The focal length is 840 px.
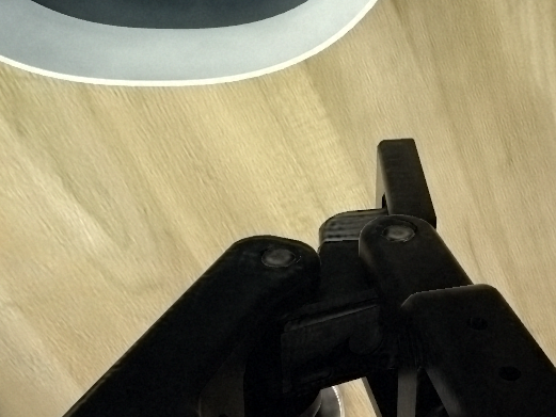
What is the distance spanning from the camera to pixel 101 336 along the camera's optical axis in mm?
410

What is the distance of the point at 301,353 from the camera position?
12.3 centimetres

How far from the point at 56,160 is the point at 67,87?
1.34 inches

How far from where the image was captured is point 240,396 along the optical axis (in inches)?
4.27

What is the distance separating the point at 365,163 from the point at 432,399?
0.264 m

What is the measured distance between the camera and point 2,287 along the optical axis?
39.5 centimetres

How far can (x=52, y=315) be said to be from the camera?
403mm

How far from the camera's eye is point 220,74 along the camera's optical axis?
210 mm

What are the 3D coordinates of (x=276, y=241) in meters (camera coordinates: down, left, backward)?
(0.005, 0.000, -0.124)

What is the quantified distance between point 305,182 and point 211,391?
0.271 m

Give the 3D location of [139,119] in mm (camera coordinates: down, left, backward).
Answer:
(-37, 57, -353)

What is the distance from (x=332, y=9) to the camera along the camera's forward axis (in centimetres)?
21.9

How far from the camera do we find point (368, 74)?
1.126 feet

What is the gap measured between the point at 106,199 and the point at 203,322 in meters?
0.273

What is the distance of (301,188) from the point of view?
370 millimetres

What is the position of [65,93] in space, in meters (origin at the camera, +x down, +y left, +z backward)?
(-0.047, 0.086, -0.347)

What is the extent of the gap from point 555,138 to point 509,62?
4.3 centimetres
